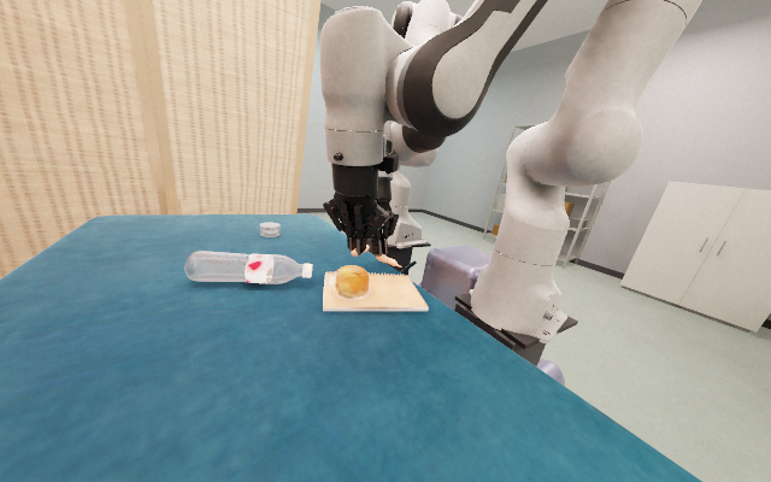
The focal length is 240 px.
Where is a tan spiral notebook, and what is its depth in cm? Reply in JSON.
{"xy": [400, 288], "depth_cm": 55.5}
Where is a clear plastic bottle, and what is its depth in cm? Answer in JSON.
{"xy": [199, 263], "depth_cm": 45.8}
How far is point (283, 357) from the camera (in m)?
0.336
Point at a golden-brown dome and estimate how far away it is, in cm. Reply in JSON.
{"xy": [347, 286], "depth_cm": 47.6}
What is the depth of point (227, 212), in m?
1.061
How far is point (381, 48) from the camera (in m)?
0.297
